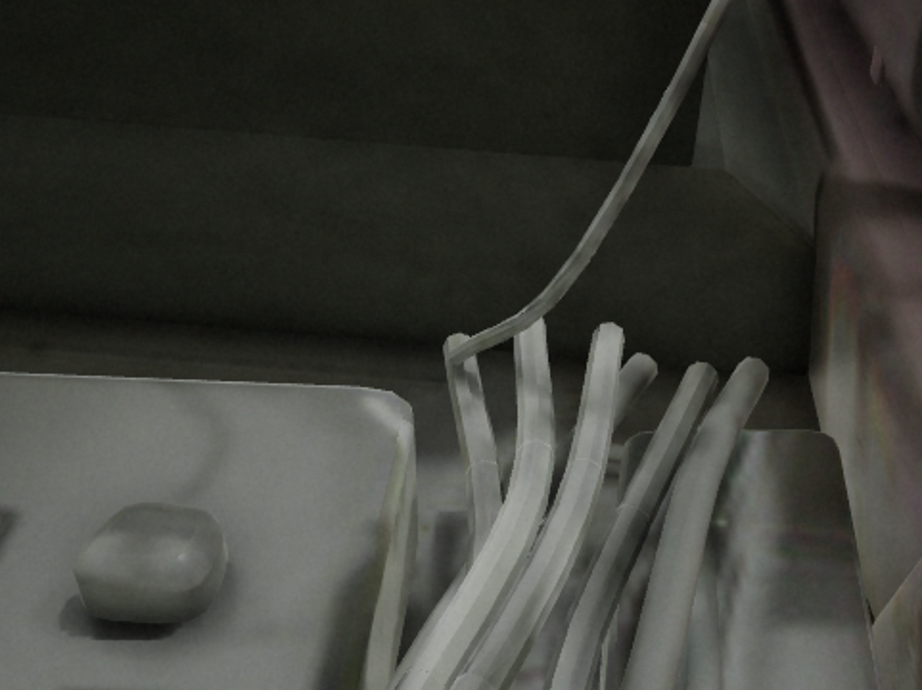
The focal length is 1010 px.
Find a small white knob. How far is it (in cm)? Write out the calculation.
Position in the image: (146, 547)
Opposite edges: (74, 561), (227, 561)
Apparent size = 227 − 74 = 153 px
True size ≈ 1.9 cm
Depth = focal length × true size / apparent size = 1010 × 1.9 / 153 = 12.5 cm
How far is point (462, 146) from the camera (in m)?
0.21
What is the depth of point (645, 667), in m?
0.11
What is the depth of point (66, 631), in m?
0.13
